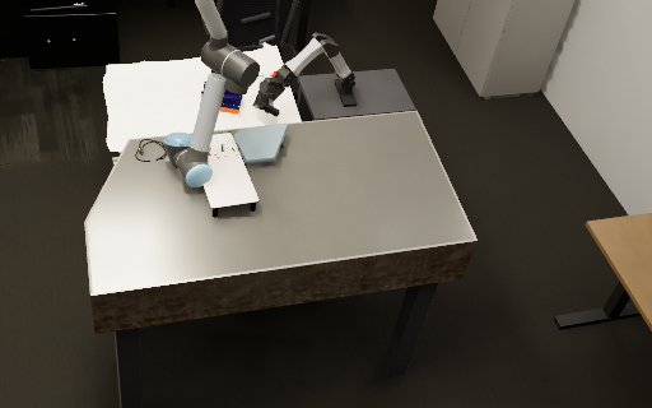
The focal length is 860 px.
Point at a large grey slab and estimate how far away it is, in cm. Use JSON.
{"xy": [303, 203], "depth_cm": 351.0}
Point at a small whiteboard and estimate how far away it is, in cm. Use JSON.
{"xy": [228, 181], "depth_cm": 346.7}
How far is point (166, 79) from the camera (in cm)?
423.0
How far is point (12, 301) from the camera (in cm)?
425.7
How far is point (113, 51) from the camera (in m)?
5.500
